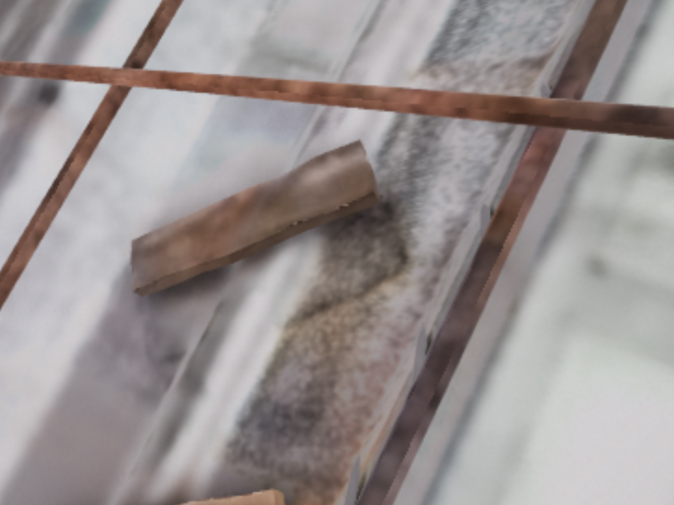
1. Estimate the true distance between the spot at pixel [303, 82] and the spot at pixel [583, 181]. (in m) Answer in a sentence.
From the spot at pixel [303, 82] to the spot at pixel [583, 181] it is 0.075 metres.
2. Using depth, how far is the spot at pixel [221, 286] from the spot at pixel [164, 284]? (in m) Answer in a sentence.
The 3D distance between the spot at pixel [221, 286] and the spot at pixel [164, 284] comes to 0.025 metres.
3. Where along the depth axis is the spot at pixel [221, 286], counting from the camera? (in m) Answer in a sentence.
The spot at pixel [221, 286] appears at a camera distance of 0.237 metres.
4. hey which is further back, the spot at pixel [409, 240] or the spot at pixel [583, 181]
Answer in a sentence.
Of the spot at pixel [409, 240] and the spot at pixel [583, 181], the more remote from the camera is the spot at pixel [409, 240].
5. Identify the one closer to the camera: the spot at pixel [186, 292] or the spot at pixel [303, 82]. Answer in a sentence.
From the camera's viewpoint, the closer of the spot at pixel [186, 292] and the spot at pixel [303, 82] is the spot at pixel [303, 82].
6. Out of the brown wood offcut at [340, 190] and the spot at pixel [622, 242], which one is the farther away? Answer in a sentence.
Out of the brown wood offcut at [340, 190] and the spot at pixel [622, 242], the one further from the camera is the brown wood offcut at [340, 190].
